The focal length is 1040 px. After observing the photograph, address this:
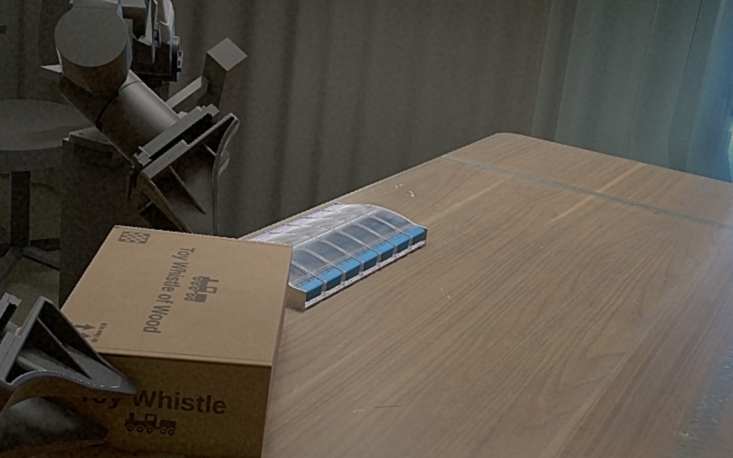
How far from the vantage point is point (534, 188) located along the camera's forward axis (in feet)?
4.297

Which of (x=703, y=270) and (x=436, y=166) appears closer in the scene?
(x=703, y=270)

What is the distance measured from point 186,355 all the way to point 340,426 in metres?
0.130

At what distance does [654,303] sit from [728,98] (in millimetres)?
1704

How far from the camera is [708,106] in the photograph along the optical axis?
99.80 inches

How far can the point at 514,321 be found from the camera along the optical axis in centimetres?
90.8

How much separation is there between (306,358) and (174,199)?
17.2 cm

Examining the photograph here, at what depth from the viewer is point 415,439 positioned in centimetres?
70.5

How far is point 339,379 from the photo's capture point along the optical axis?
773mm

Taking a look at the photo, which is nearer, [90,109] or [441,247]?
[90,109]

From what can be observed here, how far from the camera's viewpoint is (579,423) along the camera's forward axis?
75.1 centimetres

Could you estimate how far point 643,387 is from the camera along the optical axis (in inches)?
32.08

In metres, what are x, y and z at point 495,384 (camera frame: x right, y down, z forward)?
(0.098, 0.117, 0.793)

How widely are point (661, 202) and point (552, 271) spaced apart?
34.5 cm

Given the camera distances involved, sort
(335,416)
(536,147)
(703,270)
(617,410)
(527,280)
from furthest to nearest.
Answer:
(536,147) > (703,270) > (527,280) > (617,410) > (335,416)

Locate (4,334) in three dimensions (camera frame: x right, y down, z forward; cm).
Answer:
(-20.9, 6.1, 60.1)

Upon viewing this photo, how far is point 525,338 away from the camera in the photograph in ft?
2.883

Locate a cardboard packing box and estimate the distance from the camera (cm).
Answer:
(227, 303), 71.3 cm
